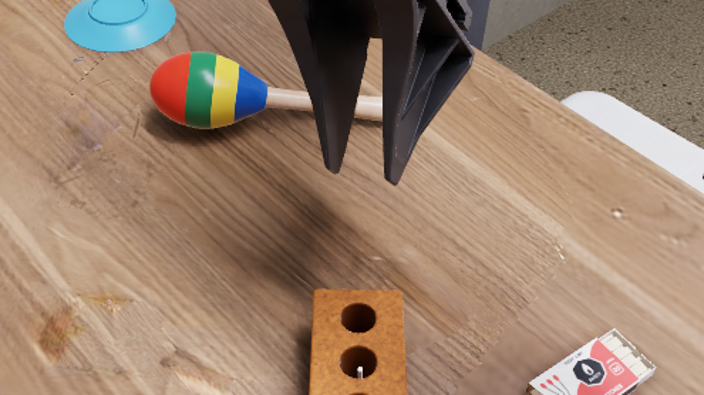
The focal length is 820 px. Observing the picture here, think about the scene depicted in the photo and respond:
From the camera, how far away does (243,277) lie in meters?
0.531

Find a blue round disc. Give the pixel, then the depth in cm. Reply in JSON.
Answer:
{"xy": [144, 24], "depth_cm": 70.1}

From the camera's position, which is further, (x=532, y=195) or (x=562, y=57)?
(x=562, y=57)

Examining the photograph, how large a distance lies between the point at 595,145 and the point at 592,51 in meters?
1.604

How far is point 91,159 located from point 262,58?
0.557ft

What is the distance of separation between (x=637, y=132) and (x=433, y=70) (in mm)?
1053

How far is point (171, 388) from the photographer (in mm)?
475

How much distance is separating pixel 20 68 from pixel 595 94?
3.393 feet

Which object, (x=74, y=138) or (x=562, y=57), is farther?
(x=562, y=57)

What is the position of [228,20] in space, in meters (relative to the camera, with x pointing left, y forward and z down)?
(0.109, 0.725, -0.156)

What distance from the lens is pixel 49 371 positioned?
18.91 inches

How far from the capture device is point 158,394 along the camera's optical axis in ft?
1.549

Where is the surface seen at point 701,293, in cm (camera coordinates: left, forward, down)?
(-22.7, 53.2, 6.2)

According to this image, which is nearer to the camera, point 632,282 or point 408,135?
point 408,135

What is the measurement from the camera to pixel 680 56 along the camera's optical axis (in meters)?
2.129

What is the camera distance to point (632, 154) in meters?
0.620

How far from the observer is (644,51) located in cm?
213.7

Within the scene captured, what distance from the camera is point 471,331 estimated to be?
507 millimetres
